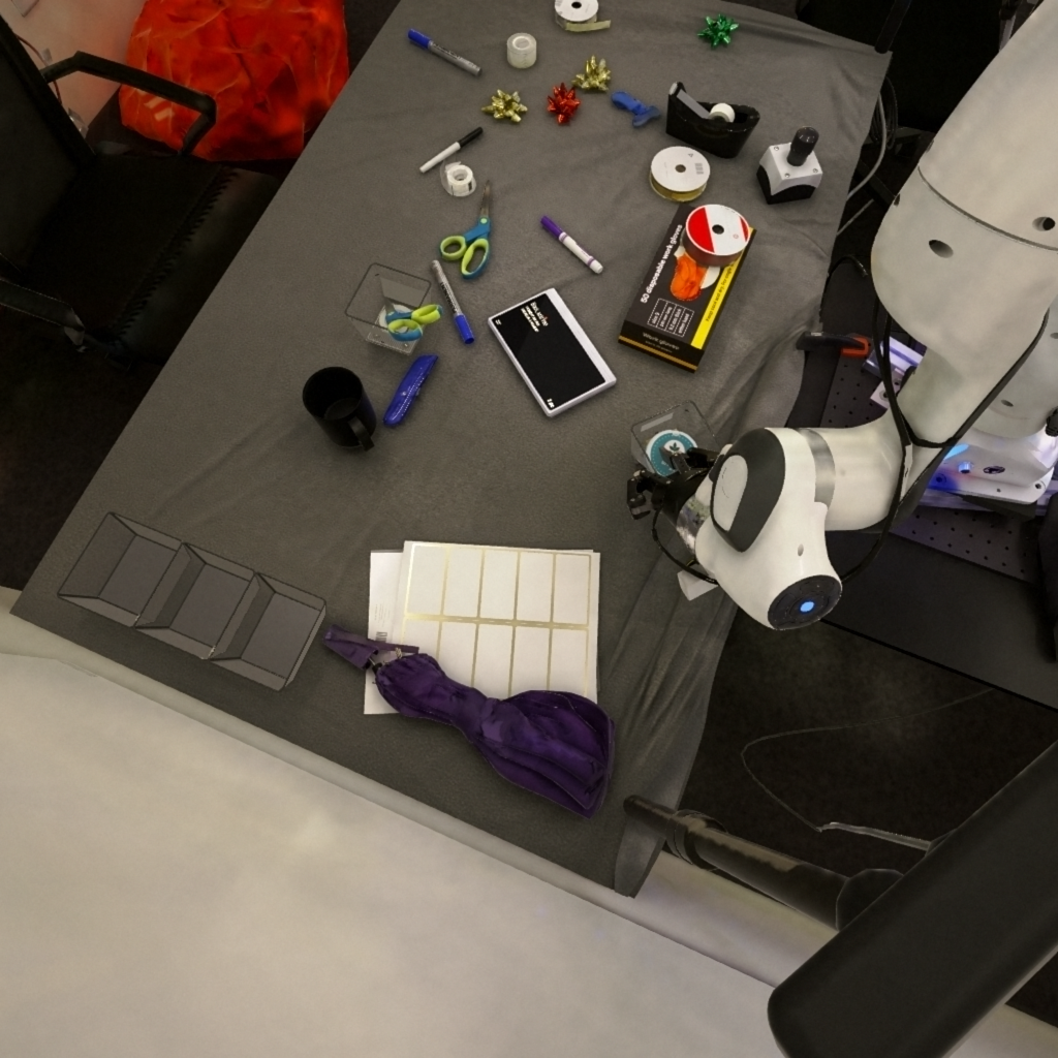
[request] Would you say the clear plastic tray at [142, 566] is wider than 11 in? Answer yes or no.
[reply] no
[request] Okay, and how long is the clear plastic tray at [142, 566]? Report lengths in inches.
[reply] 13.0 in
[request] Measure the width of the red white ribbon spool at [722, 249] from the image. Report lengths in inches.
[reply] 3.8 in
